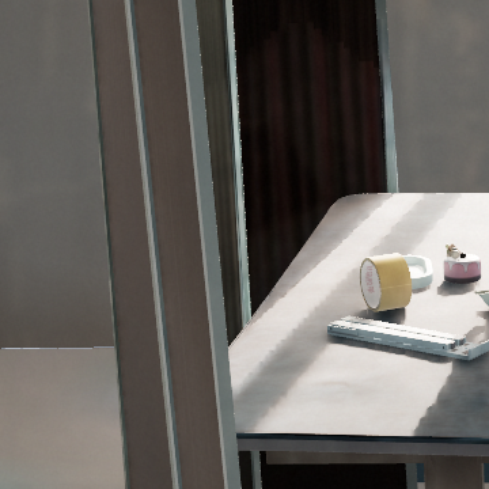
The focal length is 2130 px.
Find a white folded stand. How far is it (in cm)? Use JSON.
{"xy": [351, 326], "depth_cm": 331.6}
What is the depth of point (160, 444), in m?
2.982
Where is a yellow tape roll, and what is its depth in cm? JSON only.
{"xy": [387, 285], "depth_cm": 342.0}
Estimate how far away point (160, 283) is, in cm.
276.2
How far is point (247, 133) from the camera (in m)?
4.232
